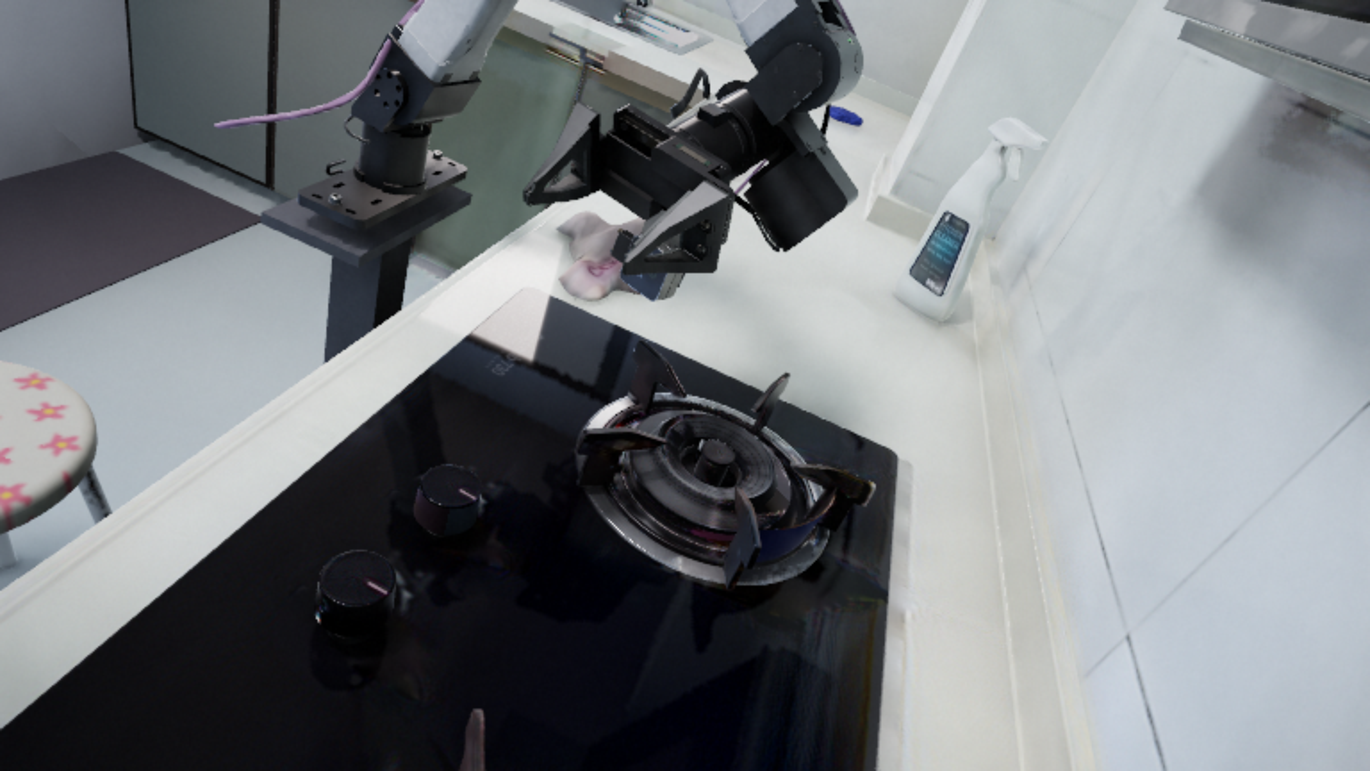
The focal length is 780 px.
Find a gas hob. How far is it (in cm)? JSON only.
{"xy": [771, 547], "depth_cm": 55.8}
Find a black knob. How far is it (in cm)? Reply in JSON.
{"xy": [370, 588], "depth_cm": 41.3}
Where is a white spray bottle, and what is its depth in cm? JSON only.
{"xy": [940, 243], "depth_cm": 103.8}
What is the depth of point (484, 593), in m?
0.48
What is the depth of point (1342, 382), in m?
0.42
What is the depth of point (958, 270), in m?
1.03
